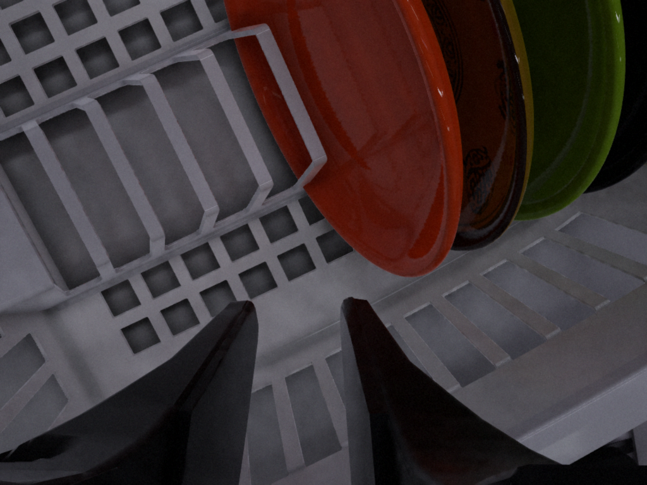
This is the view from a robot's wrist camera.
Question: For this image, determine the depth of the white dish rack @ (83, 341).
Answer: 12.2 inches

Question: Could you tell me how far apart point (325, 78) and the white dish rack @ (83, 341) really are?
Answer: 6.5 inches

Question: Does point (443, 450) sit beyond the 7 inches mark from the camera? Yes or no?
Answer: no

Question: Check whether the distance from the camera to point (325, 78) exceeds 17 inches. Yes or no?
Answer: no

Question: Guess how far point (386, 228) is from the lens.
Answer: 10.4 inches

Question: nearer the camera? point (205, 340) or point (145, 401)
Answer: point (145, 401)

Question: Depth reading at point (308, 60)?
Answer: 10.7 inches

